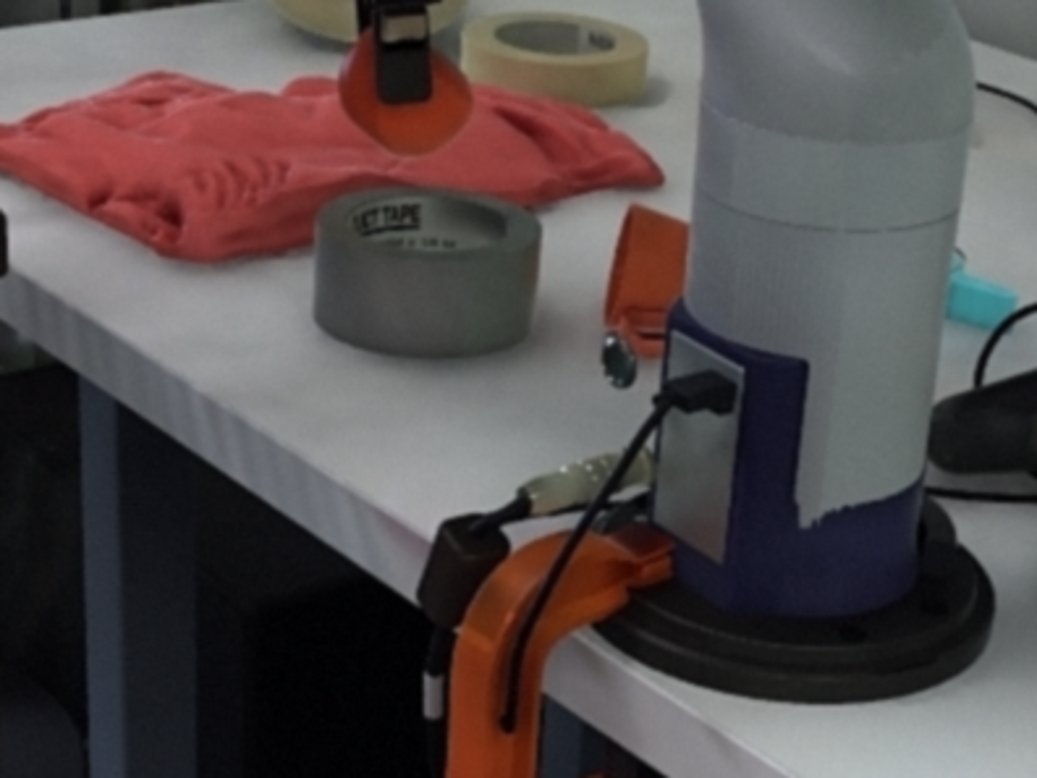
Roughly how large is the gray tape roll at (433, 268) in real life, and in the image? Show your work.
True size ≈ 10.2 cm
Edges: (314, 268), (539, 276)
Size in the image = √((539 − 314)² + (276 − 268)²) = 225 px
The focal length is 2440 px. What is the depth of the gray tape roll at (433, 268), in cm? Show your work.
Depth = focal length × true size ÷ size in the image = 2440 × 10.2 ÷ 225 = 110.6 cm
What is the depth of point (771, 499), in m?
0.846
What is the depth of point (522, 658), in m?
0.839
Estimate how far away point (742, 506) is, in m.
0.848
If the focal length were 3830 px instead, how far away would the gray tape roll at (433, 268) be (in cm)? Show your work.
Depth = focal length × true size ÷ size in the image = 3830 × 10.2 ÷ 225 = 173.6 cm
